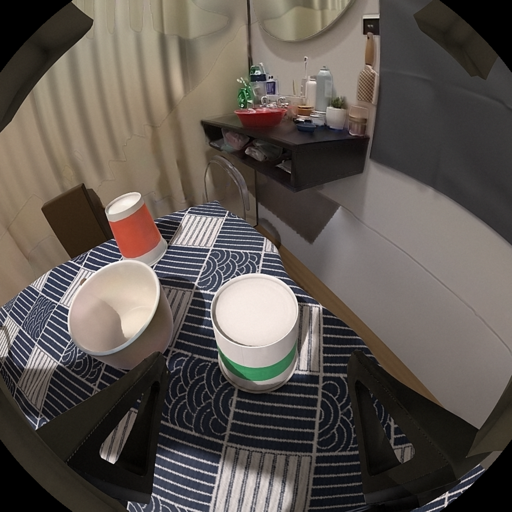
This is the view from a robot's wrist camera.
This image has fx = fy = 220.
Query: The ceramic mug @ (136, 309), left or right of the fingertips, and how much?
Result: 5.6 inches left.
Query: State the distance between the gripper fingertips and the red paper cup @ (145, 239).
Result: Around 9.4 inches, I'd say.
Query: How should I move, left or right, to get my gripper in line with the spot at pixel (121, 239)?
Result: Left.
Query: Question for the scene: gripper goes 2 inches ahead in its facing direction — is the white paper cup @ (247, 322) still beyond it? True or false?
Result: False
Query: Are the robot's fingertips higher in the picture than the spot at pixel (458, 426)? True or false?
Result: True.
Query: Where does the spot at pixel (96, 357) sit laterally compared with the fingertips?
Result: From here, 5.1 inches left.
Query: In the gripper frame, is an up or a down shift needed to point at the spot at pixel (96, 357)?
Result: You'd move down.
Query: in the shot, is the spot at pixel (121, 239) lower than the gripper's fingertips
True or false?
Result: False.
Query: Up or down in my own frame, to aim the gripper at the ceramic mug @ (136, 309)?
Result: Go down.
